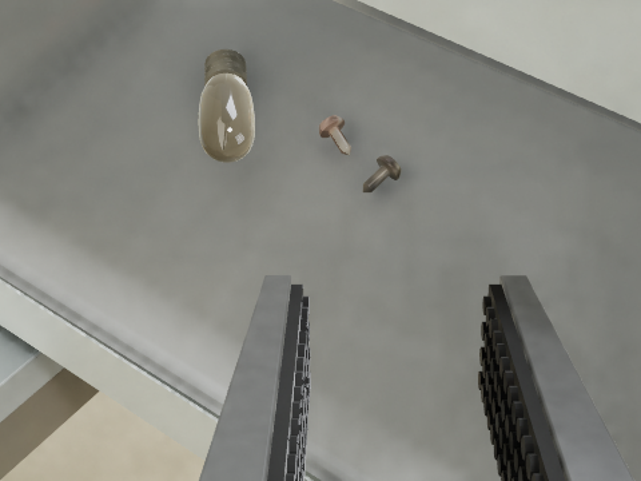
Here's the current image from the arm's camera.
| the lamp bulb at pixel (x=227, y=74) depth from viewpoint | 31.1 centimeters |
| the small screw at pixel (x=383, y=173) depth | 29.6 centimeters |
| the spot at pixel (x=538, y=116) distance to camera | 31.8 centimeters |
